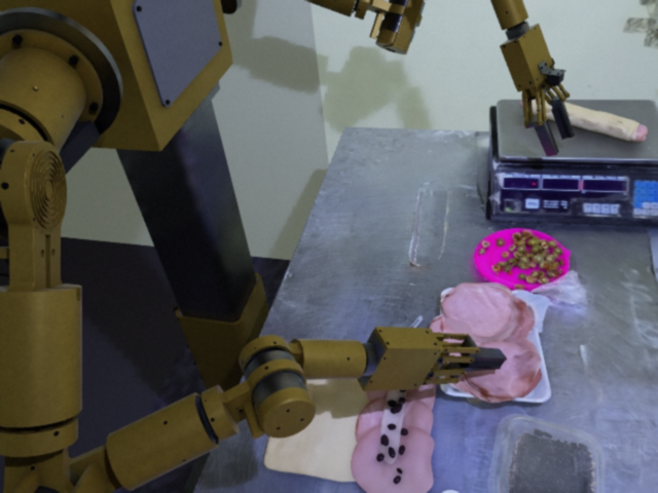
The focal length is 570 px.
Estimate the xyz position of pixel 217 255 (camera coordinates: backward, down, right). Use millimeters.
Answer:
(-1117, 17, -219)

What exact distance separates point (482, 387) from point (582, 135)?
651 millimetres

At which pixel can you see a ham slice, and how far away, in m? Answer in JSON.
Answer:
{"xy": [480, 313], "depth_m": 0.992}

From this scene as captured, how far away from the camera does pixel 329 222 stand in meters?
1.27

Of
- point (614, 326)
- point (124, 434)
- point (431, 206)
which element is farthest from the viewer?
point (431, 206)

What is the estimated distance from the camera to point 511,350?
0.92m

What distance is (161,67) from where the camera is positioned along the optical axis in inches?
32.60

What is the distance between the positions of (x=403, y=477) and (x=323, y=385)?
20.3cm

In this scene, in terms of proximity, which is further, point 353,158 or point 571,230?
point 353,158

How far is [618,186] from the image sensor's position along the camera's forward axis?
115.4 cm

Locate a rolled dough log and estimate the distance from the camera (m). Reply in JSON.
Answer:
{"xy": [596, 121], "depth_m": 1.196}

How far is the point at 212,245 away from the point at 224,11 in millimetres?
441

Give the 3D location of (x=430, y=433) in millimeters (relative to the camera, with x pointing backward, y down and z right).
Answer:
(-851, 280, 151)

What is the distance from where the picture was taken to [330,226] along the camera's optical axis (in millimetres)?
1258

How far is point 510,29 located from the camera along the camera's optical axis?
104.6cm

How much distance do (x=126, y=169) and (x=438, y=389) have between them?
0.66 metres

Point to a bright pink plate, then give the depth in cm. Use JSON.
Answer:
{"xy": [490, 255], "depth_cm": 114.0}

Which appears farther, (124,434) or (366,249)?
(366,249)

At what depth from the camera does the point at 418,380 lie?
31.35 inches

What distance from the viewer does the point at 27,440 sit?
528 millimetres
